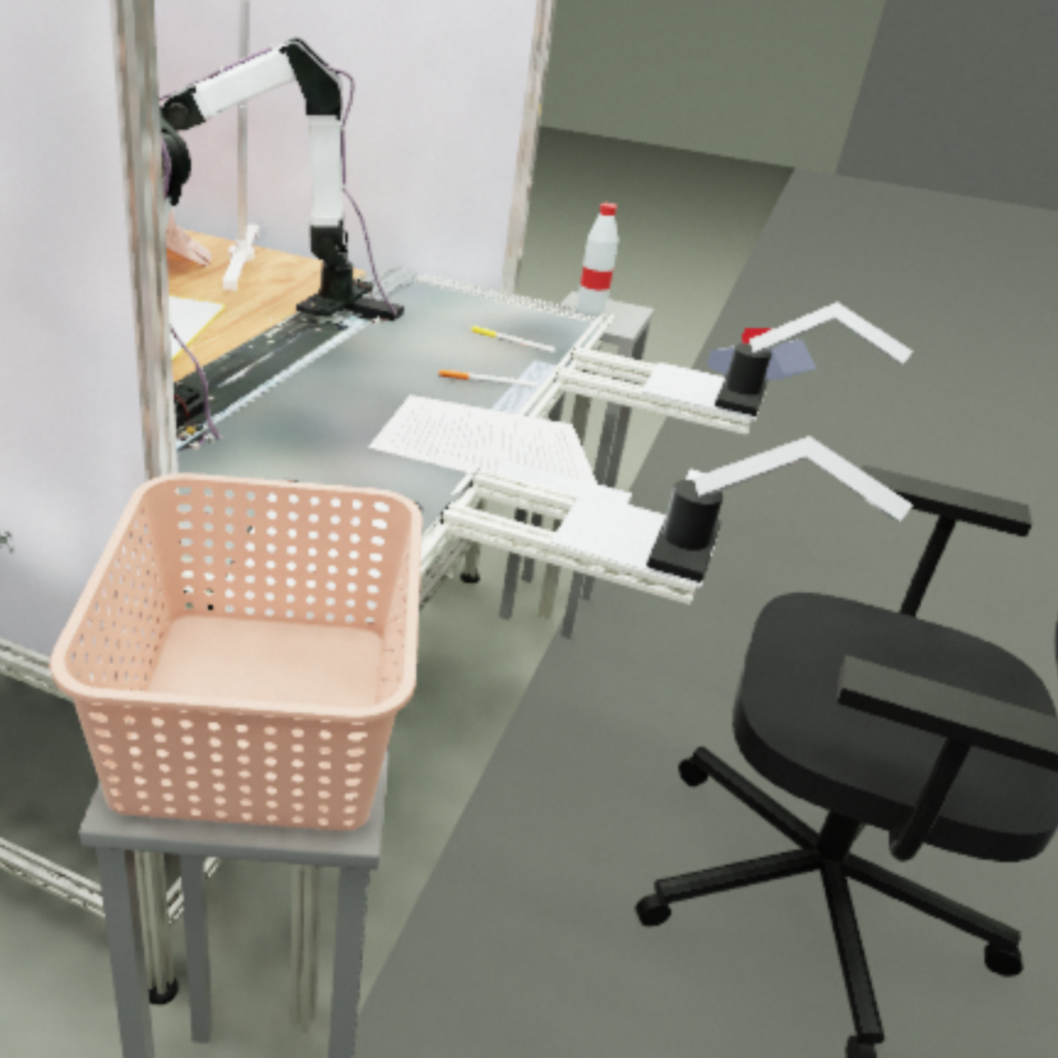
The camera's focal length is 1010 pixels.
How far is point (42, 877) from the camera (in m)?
1.515
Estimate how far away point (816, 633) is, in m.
1.674
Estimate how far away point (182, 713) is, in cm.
78.5
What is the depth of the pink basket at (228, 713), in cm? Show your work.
Physical size ≈ 28.9 cm
Edges: (59, 637), (416, 663)
Size in the image = sqrt((416 - 59)^2 + (663 - 637)^2) = 358 px
Depth = focal length * physical size / size in the image = 1010 * 28.9 / 358 = 81.5 cm
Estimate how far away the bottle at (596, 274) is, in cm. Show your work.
Physical size ≈ 21.8 cm
Edges: (590, 315), (608, 203)
Size in the image = sqrt((608 - 590)^2 + (315 - 203)^2) = 113 px
Depth = focal length * physical size / size in the image = 1010 * 21.8 / 113 = 194.8 cm
